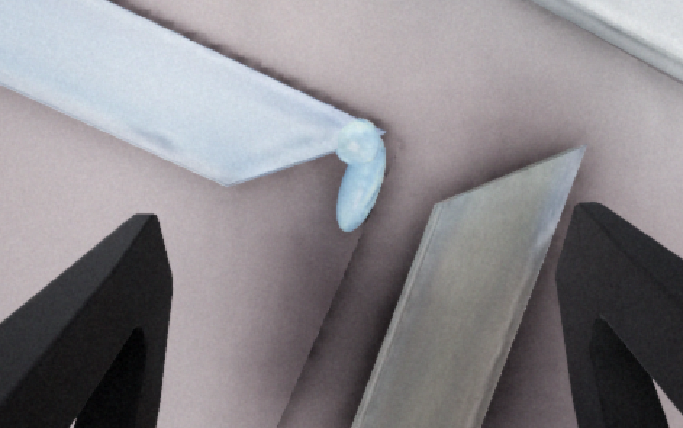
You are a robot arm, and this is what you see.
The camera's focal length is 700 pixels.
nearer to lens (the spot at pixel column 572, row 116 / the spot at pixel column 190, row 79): The spot at pixel column 190, row 79.
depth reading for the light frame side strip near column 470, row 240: 17.7 centimeters.
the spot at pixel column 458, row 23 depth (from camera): 18.7 centimeters.
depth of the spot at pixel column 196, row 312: 17.7 centimeters.
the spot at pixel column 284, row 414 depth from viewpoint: 18.4 centimeters.
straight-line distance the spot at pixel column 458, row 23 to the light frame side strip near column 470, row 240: 5.8 centimeters.
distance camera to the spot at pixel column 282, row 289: 17.9 centimeters.
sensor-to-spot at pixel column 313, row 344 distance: 18.4 centimeters.
